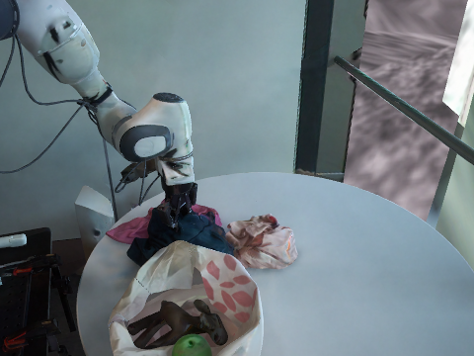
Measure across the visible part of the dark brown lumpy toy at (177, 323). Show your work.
Physical size ≈ 20.5 cm
Endpoints: (127, 326), (222, 321)
Size in pixels = √((222 - 127)² + (326 - 321)²) = 95 px
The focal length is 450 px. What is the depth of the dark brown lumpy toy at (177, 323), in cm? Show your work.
Depth = focal length · physical size / size in pixels = 450 · 20.5 / 95 = 97.1 cm
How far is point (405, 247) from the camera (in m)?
1.232
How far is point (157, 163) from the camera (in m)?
1.033
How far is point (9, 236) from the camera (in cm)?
118.9
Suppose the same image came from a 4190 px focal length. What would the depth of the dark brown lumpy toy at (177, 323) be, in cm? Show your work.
Depth = focal length · physical size / size in pixels = 4190 · 20.5 / 95 = 904.2 cm
